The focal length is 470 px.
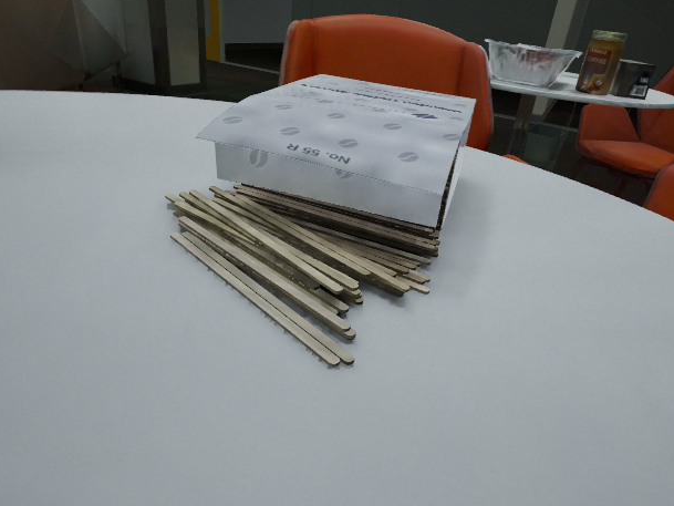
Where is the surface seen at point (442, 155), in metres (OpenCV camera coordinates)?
(0.060, -0.055, 0.264)

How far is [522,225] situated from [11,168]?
1.216ft

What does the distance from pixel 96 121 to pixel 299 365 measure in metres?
0.398

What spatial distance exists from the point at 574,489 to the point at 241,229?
202 mm

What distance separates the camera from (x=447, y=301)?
0.245 meters

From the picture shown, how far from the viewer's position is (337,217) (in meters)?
0.302

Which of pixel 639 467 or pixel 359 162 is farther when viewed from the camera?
pixel 359 162

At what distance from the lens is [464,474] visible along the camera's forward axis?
0.500 ft

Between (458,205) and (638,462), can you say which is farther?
(458,205)

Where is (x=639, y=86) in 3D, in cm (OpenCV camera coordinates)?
(84.5, -46.4, 127.2)

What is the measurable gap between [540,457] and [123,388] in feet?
0.494

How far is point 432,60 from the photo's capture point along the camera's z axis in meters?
1.218

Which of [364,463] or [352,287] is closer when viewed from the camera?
[364,463]

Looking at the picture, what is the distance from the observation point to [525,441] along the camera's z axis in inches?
6.55

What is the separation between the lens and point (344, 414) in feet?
0.562

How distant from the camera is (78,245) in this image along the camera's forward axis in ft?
0.860

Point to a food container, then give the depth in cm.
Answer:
(504, 57), 131.4 cm

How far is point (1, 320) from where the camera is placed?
0.202 metres

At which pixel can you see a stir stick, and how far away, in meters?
(283, 227), 0.282 meters
